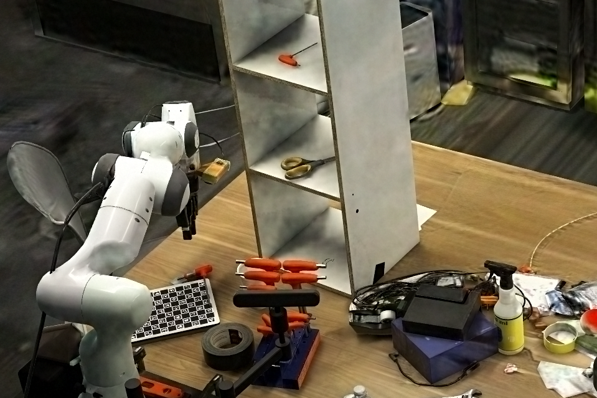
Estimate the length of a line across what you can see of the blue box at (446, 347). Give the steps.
Actual span ~ 24.3 cm
Edges: (398, 352), (497, 343)
Span in the image = sqrt((497 - 398)**2 + (352 - 343)**2) = 99 px
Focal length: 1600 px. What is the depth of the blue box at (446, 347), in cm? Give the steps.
Depth = focal length * actual span / span in the image = 1600 * 24.3 / 99 = 392.7 cm
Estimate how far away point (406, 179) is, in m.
4.110
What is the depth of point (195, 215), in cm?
410.6
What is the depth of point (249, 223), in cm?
438.9
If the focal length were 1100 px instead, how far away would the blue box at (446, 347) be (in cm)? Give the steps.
Depth = focal length * actual span / span in the image = 1100 * 24.3 / 99 = 270.0 cm
